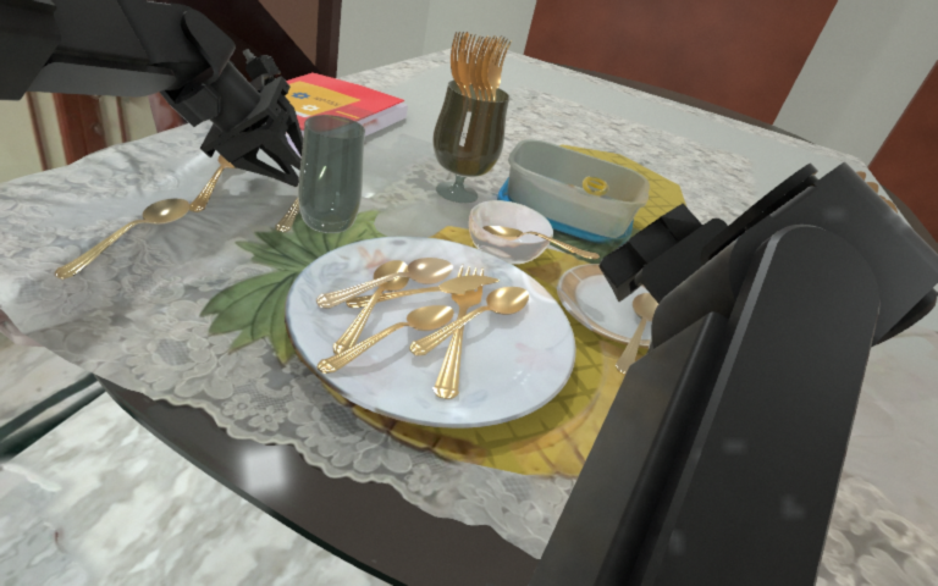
Which is closest to the camera between the standing fork near (464, 81) and the gold utensil near (451, 368)?
The gold utensil is nearer.
How far away does the empty drinking glass near (326, 199) sit from the point where this was shot?
Approximately 60.0 centimeters.
Is the empty drinking glass near (326, 199) more than 3 centimeters wide, edge to edge? (yes/no)
yes
What is the longest dimension of the empty drinking glass near (326, 199)?
Around 12.5 centimeters, longest side.
Which one is less deep in the scene, the pale plastic tub or the gold spoon near (163, 209)?
The gold spoon is nearer the lens.
Any idea how far the empty drinking glass near (326, 199) is from the gold utensil near (451, 368)?
24.1 centimeters or so.
